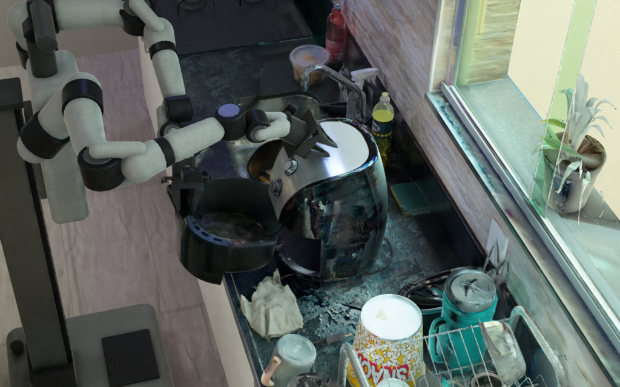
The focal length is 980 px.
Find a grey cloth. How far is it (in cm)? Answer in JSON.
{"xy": [266, 311], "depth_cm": 221.7}
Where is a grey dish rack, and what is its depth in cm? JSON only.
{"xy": [353, 358], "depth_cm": 184.2}
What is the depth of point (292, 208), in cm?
218.8
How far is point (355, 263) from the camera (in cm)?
228.4
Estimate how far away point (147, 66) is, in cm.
377.6
